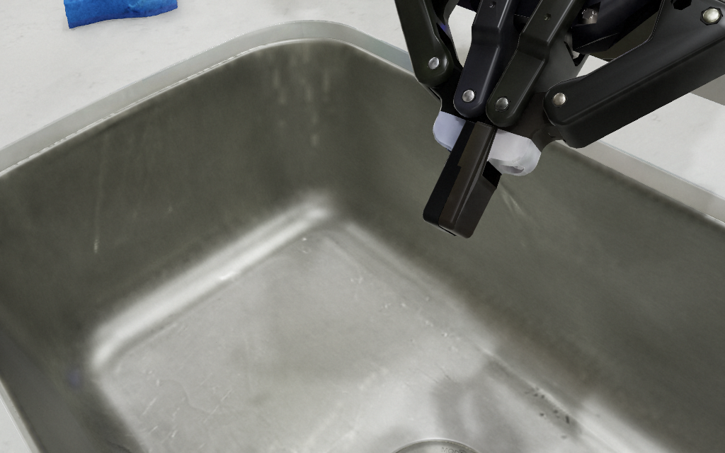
Is pixel x=524, y=93 farther from the camera than pixel x=126, y=316, or is it the other way around? Reply in plain English. Pixel x=126, y=316, I'd say.
Is pixel x=625, y=167 farther from the camera than pixel x=404, y=387, or is it the other way around? Reply in plain English. Pixel x=404, y=387, I'd say.
Is pixel x=253, y=80 farther from the camera than pixel x=44, y=166, or is it the other way around? Reply in plain English. Pixel x=253, y=80, I'd say.
What distance is pixel x=177, y=338 from the camera at? Reply in plain English. The depth is 0.698 metres.
Pixel x=625, y=167 is how far from pixel x=44, y=166? Reply in plain English. approx 0.481 metres
